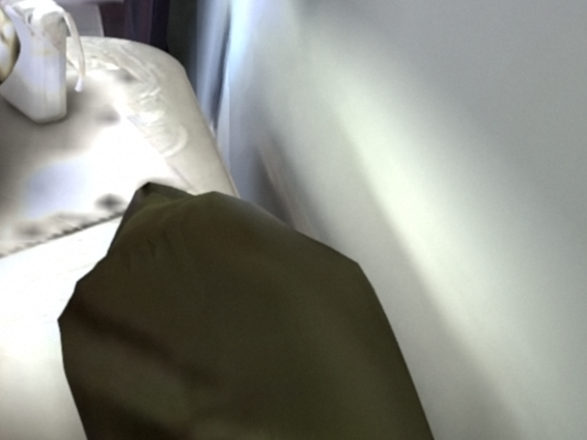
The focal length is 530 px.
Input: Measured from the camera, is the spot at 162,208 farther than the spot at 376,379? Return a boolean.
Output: True
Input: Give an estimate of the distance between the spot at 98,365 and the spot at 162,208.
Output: The spot at 98,365 and the spot at 162,208 sit about 4.4 centimeters from each other.
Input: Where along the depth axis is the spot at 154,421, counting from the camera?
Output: Measured from the camera, the spot at 154,421 is 7.8 centimeters away.
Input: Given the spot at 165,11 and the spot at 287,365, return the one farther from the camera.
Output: Comparing the spot at 165,11 with the spot at 287,365, the object at greater depth is the spot at 165,11.
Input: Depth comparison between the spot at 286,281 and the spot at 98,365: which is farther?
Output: Ranking the spot at 286,281 and the spot at 98,365 by depth, the farther comes out as the spot at 286,281.
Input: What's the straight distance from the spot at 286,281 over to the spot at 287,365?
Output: distance from the spot at 286,281 to the spot at 287,365 is roughly 2.1 centimeters
